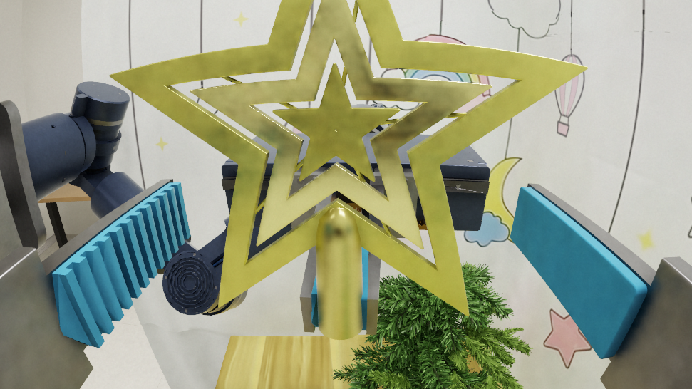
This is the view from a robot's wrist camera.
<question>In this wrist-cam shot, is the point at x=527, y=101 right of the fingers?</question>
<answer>Yes</answer>
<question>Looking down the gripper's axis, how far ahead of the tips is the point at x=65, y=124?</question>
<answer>Approximately 0.257m</answer>
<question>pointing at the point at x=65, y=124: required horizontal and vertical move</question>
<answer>Left 0.369m, up 0.018m</answer>
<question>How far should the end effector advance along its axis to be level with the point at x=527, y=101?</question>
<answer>Approximately 0.008m</answer>
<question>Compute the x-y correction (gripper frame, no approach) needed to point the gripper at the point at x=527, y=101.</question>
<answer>Right 0.049m, up 0.030m</answer>
